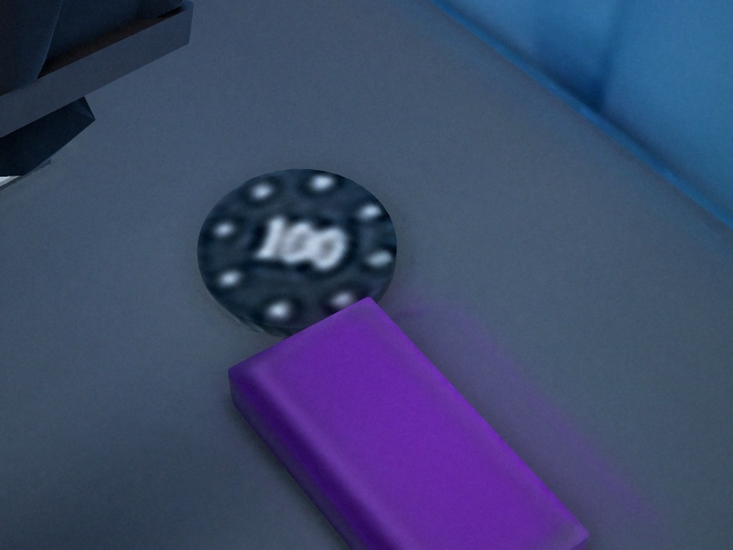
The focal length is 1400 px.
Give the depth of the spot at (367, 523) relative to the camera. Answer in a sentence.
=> It's roughly 0.233 m from the lens.
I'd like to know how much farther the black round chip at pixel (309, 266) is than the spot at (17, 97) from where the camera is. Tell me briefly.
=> 0.177 m farther.
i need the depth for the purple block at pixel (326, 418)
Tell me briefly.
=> Estimated at 0.243 m.
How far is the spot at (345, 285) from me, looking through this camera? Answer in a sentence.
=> I'd estimate 0.269 m.
